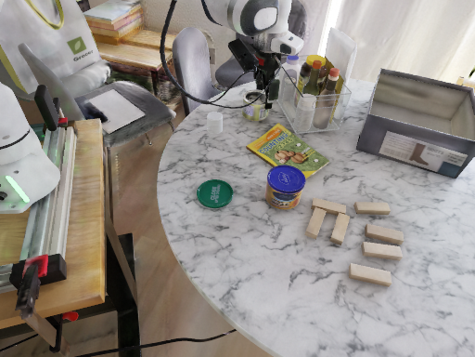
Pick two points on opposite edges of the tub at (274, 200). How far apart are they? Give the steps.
Actual span ≈ 8.0 cm
Edges: (265, 193), (299, 201)
Span in pixels = √((299 - 265)² + (201 - 193)²) = 35 px
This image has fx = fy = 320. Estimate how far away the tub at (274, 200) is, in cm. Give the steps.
Depth = focal length · actual span / span in pixels = 320 · 8.0 / 35 = 73.1 cm
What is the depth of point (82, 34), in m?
1.656
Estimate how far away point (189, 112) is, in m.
1.314
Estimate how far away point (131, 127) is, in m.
1.417
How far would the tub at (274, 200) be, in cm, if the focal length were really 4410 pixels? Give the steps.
Depth = focal length · actual span / span in pixels = 4410 · 8.0 / 35 = 1008.0 cm
